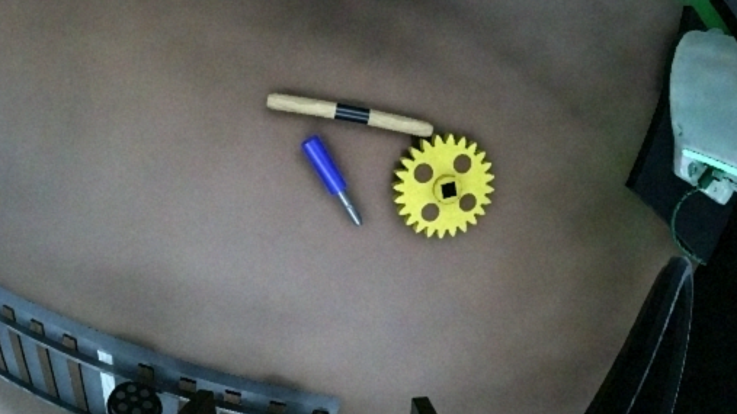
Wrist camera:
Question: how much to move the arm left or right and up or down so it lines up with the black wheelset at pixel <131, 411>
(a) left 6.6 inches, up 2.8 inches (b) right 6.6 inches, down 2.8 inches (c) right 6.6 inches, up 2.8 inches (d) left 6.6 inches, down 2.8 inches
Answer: (d) left 6.6 inches, down 2.8 inches

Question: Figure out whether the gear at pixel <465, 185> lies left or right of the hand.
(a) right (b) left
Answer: (a) right

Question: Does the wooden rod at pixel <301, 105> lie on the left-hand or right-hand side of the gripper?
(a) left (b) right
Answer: (a) left

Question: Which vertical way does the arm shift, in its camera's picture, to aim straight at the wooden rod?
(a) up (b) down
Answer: (a) up

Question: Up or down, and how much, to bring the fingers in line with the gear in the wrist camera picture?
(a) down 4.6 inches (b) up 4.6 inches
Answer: (b) up 4.6 inches

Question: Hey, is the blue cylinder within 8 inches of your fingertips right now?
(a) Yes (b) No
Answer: (a) Yes

